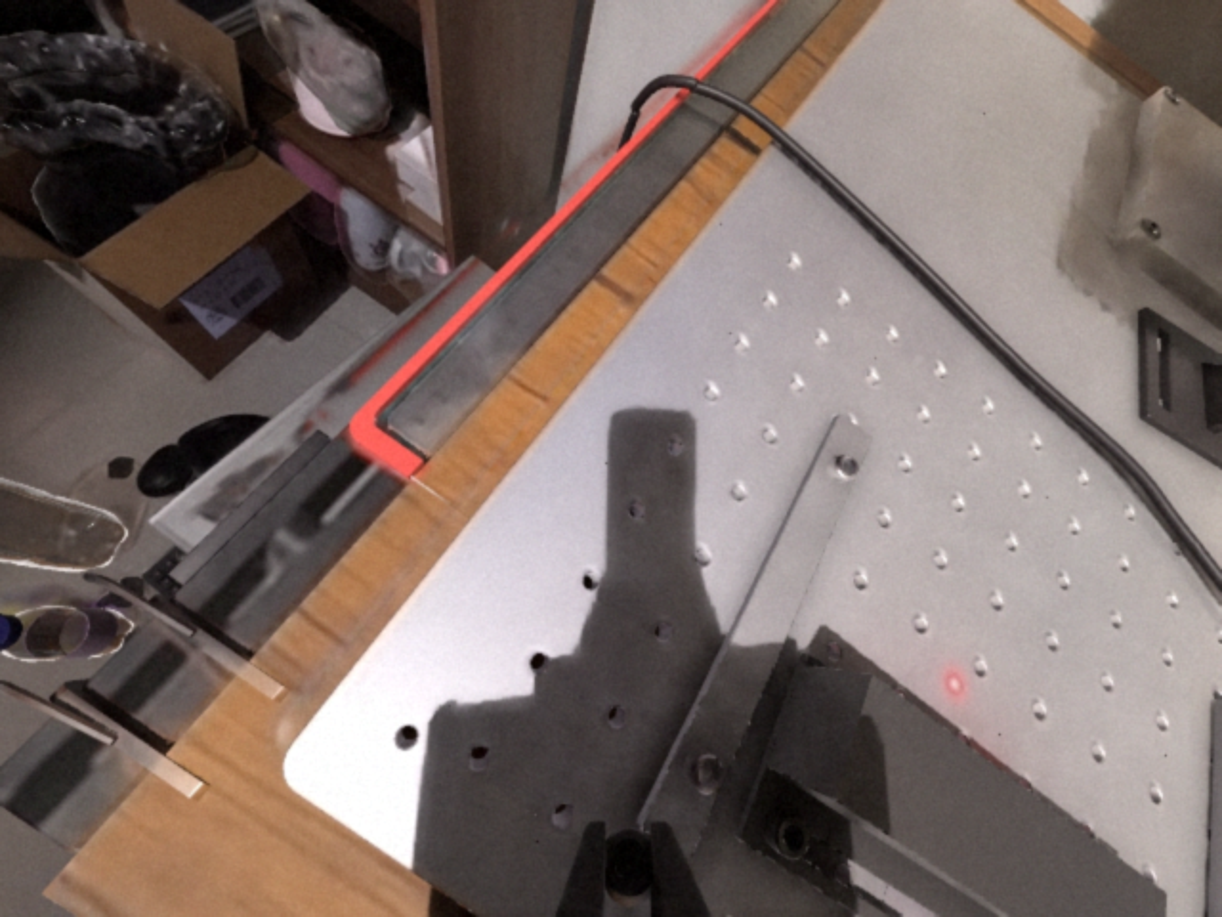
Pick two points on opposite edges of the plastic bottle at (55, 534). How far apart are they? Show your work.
Real size ≈ 9.6 cm
Edge pixels: (45, 569), (66, 499)
Size in pixels = √((66 - 45)² + (569 - 499)²) = 73 px
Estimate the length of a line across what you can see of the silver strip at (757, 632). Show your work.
Real size ≈ 1.6 cm
Edge pixels: (733, 622), (782, 644)
Size in pixels = √((782 - 733)² + (644 - 622)²) = 54 px
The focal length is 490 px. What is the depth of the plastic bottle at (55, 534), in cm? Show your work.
Distance = focal length × real size / size in pixels = 490 × 9.6 / 73 = 64.4 cm
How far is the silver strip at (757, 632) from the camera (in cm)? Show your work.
Distance = focal length × real size / size in pixels = 490 × 1.6 / 54 = 14.5 cm
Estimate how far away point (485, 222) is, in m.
0.716
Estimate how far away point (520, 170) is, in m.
0.711
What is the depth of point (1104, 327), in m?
0.241
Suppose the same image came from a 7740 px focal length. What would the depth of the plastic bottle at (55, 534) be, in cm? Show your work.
Distance = focal length × real size / size in pixels = 7740 × 9.6 / 73 = 1017.9 cm
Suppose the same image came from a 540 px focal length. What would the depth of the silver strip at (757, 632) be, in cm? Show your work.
Distance = focal length × real size / size in pixels = 540 × 1.6 / 54 = 16.0 cm
